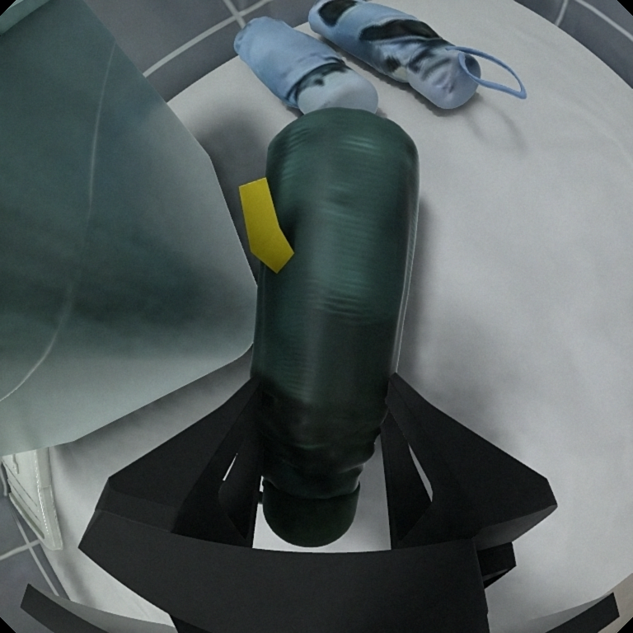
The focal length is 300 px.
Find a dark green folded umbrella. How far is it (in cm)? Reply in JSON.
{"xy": [358, 246], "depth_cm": 9.0}
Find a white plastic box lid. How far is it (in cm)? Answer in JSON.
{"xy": [39, 508], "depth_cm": 20.6}
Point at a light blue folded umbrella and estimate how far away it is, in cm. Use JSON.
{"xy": [399, 42], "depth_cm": 13.5}
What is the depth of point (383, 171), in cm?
9.0
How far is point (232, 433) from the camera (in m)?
0.070
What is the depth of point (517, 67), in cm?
15.2
